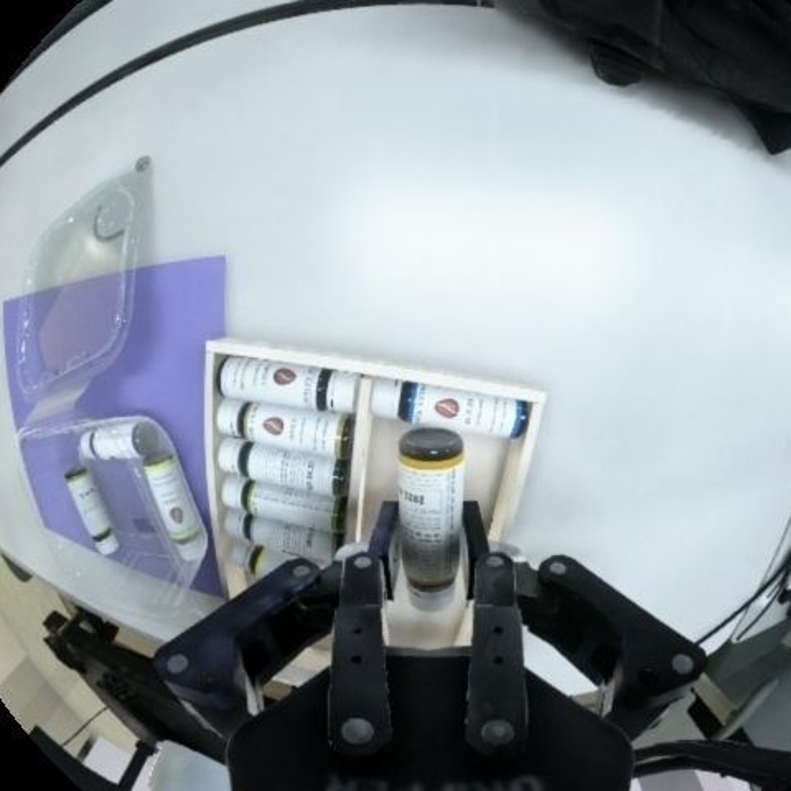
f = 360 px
Which way, up or down in its own camera frame, should the end effector shift to point directly at the clear container at column 68, row 267?
Answer:
up
Tell me if the clear container at column 68, row 267 is further right than the fingers.
Answer:
No
How far ahead along the tool axis is the clear container at column 68, row 267 from the TCP? Answer in cm. Digits only.
Answer:
5
